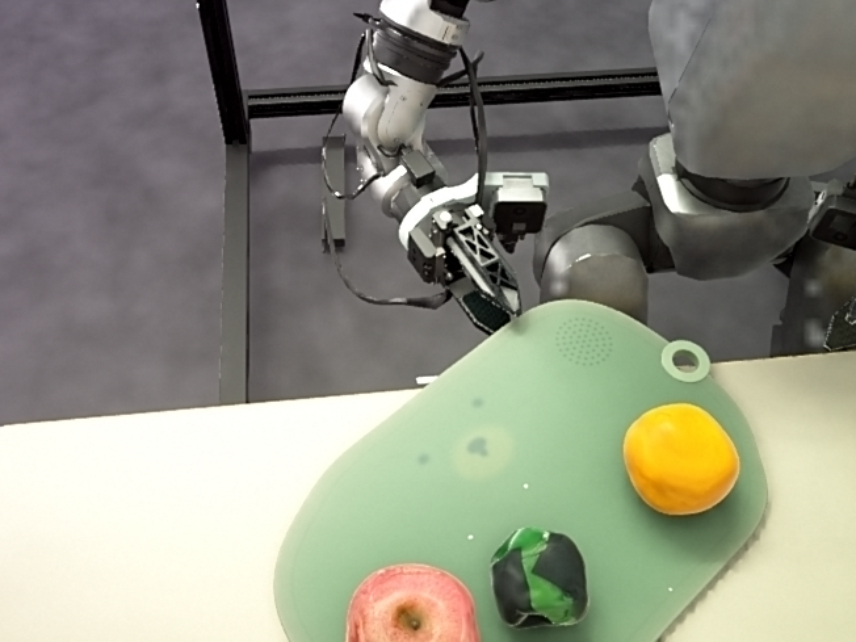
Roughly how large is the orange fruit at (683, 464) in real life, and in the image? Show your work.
Actual size ≈ 6.5 cm
Opposite edges: (648, 412), (711, 506)
Size in pixels = sqrt((711 - 648)^2 + (506 - 412)^2) = 113 px
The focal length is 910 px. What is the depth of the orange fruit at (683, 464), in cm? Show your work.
Distance from the camera = focal length * actual size / size in pixels = 910 * 6.5 / 113 = 52.3 cm
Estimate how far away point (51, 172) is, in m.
1.80
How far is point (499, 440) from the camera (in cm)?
59.7
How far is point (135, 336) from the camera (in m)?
1.58
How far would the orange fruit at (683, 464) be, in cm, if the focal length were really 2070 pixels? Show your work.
Distance from the camera = focal length * actual size / size in pixels = 2070 * 6.5 / 113 = 119.1 cm
